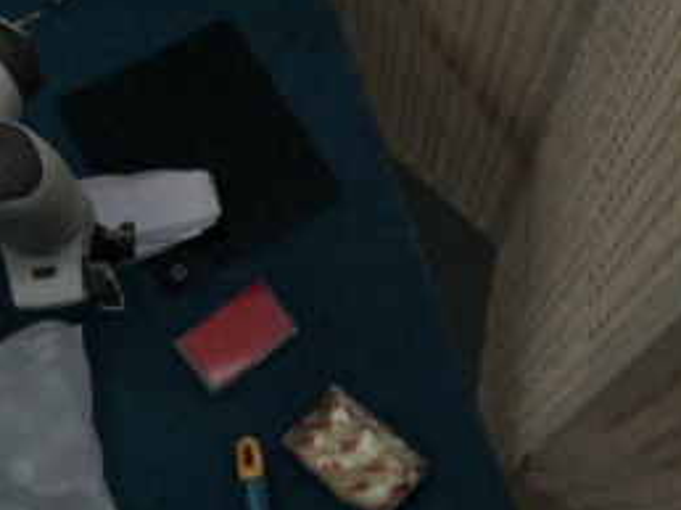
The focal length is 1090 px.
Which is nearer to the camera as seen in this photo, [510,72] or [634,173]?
[634,173]

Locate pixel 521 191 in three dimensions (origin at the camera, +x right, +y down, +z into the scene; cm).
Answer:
(29.9, -10.5, 178.5)

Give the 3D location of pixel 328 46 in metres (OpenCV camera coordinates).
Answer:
(-0.014, -0.270, 1.423)

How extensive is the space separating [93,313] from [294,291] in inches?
9.27

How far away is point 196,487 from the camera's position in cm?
126.7

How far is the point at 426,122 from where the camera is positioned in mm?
1884

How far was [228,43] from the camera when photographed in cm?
142.3

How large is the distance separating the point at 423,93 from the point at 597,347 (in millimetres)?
995

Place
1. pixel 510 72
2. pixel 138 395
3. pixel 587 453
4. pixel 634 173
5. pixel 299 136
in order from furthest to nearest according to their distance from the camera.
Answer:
pixel 510 72 → pixel 299 136 → pixel 138 395 → pixel 587 453 → pixel 634 173

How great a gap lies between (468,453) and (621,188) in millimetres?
500

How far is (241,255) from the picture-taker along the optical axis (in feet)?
4.402

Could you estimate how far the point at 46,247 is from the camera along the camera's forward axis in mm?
1019

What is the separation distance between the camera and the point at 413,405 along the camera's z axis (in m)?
1.288

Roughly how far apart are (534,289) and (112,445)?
1.759ft

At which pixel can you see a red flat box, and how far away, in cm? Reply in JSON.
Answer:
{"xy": [254, 310], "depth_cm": 131.6}

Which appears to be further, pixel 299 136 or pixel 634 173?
pixel 299 136

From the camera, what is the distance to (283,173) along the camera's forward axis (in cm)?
137.1

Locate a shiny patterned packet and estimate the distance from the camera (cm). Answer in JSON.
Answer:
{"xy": [365, 476], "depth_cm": 123.1}

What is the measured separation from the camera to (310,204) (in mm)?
1359

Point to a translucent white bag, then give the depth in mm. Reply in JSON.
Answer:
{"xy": [11, 474], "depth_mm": 1211}
